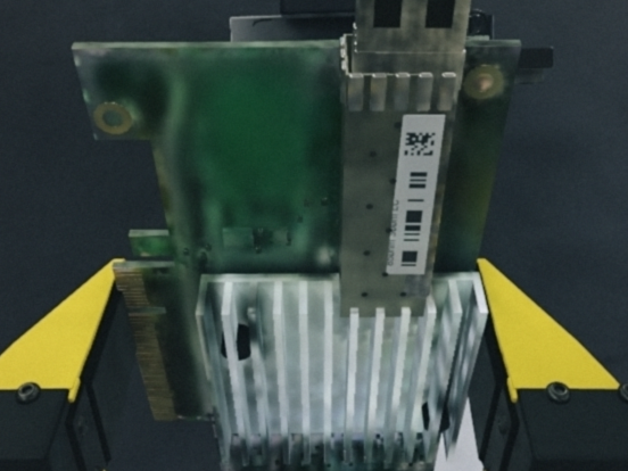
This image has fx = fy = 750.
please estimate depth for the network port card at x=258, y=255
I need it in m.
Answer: 0.134 m.
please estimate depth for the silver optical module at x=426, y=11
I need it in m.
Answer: 0.089 m.
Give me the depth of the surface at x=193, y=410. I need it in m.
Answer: 0.169 m.
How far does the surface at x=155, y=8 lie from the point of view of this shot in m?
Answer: 0.484 m.
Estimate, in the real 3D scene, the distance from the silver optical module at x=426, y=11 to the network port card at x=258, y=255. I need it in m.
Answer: 0.059 m.
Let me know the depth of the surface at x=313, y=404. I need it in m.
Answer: 0.160 m.
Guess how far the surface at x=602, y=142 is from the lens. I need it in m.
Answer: 0.385 m.
